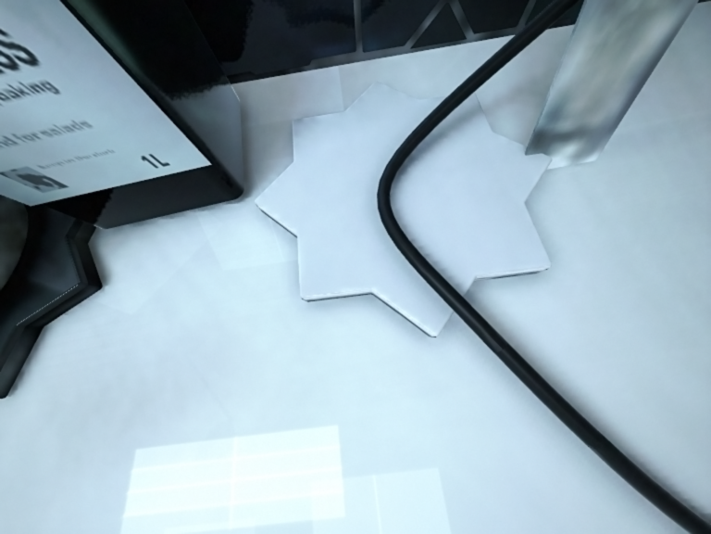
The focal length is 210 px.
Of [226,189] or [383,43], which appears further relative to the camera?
[383,43]

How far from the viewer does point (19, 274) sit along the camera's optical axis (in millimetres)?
102

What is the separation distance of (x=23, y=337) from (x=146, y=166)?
0.326 ft

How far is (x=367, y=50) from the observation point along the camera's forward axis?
0.463ft

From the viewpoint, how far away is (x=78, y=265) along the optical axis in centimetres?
10.3

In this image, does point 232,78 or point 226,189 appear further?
point 232,78

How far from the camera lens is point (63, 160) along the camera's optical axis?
0.08 meters

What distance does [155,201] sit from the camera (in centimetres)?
10.3

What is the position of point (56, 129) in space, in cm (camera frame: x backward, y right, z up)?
(-6.7, -9.5, 4.4)

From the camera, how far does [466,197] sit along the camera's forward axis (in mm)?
97

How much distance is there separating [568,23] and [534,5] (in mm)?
33

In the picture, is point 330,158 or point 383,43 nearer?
point 330,158

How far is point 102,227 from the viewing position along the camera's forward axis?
4.37 inches

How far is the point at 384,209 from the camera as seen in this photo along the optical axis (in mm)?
90

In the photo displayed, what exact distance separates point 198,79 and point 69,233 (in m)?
0.10

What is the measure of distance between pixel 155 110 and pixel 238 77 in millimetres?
113

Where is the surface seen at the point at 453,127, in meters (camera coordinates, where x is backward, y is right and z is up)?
(-0.111, 0.051, 0.073)

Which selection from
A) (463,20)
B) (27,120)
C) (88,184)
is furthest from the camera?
(463,20)

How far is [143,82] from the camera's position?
0.06 metres

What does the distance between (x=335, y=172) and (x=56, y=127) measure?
93mm

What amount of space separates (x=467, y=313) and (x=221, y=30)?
200 millimetres

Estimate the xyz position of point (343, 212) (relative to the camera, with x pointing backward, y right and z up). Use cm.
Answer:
(-10.0, -0.6, 2.5)

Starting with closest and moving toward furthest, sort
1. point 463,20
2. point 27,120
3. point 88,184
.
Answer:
point 27,120, point 88,184, point 463,20
